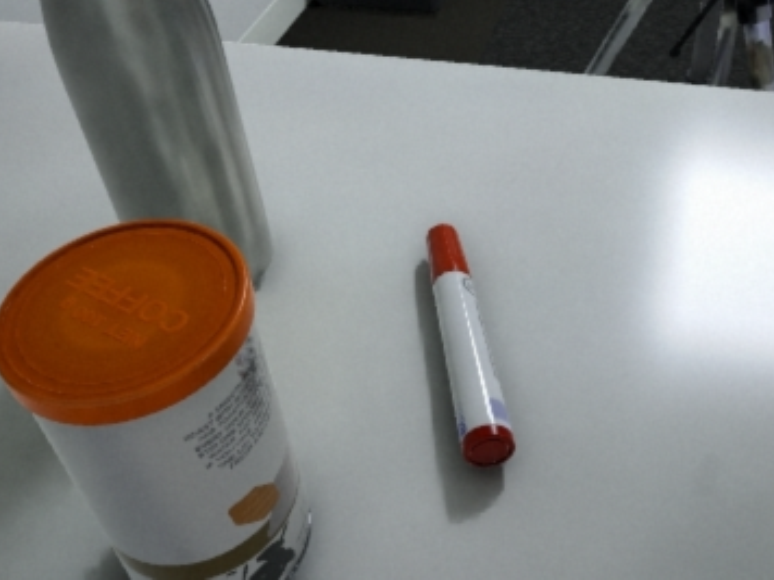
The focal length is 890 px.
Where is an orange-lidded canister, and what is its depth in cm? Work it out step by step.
Location: (148, 331)
Endpoints: (4, 382), (245, 261)
Size in pixels = √((245 − 4)² + (382 − 261)²) = 270 px
Physical size ≈ 7.4 cm
Distance = focal length × physical size / size in pixels = 890 × 7.4 / 270 = 24.4 cm
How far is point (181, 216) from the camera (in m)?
0.402
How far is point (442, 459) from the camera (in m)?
0.368
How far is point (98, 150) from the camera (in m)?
0.385
